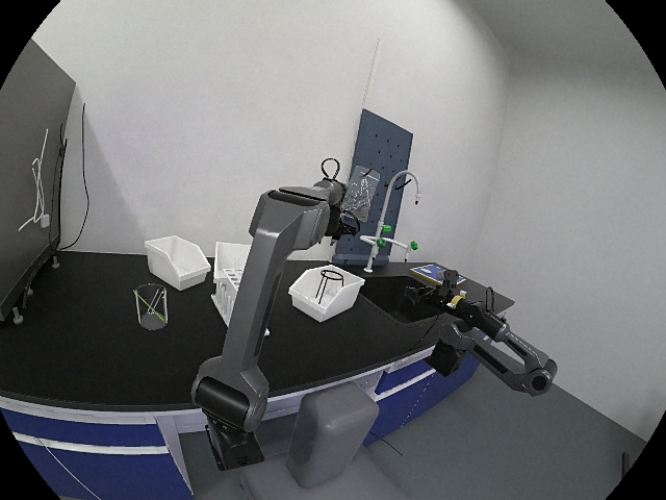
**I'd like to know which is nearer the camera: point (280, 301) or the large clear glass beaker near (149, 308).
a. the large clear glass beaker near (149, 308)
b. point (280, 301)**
a

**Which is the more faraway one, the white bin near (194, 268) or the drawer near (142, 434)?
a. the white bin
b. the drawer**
a

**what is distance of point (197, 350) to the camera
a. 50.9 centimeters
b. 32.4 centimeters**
a

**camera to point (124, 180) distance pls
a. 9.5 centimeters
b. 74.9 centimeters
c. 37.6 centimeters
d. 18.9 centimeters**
b

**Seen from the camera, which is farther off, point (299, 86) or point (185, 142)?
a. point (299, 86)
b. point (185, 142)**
a

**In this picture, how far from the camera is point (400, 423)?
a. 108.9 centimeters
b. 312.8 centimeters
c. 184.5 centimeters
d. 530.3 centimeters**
a

